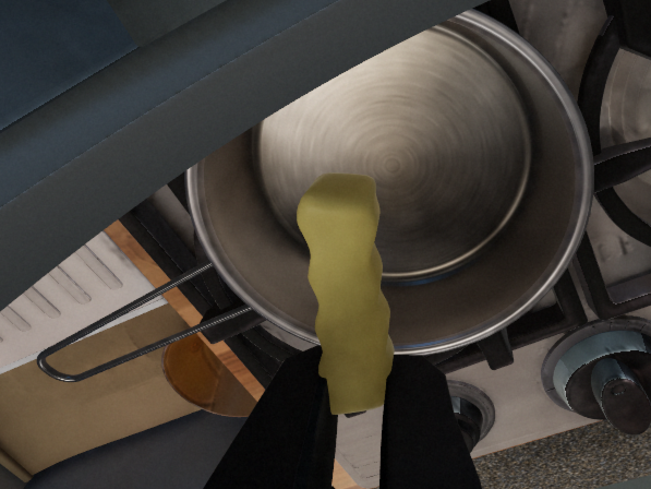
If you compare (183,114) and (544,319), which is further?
(544,319)

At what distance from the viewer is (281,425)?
0.277 ft

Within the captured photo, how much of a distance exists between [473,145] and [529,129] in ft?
0.054

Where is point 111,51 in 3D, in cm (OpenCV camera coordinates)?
(-4.3, -4.1, 9.9)

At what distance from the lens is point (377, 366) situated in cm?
9.1

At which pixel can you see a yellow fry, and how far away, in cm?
[349,263], 7.7 cm

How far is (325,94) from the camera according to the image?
0.400ft

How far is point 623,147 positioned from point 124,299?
21.1cm

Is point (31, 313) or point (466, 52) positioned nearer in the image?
point (466, 52)

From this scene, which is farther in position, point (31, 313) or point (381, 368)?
point (31, 313)

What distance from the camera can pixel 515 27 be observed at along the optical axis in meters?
0.113

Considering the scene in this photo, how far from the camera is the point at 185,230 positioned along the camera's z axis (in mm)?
184

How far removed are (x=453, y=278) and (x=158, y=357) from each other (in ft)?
0.975

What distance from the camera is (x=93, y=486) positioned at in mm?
412

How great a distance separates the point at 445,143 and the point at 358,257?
0.210 feet

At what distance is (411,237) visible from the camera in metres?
0.143

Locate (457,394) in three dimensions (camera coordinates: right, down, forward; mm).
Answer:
(63, 68, 205)

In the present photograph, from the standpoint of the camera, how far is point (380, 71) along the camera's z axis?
0.380 feet
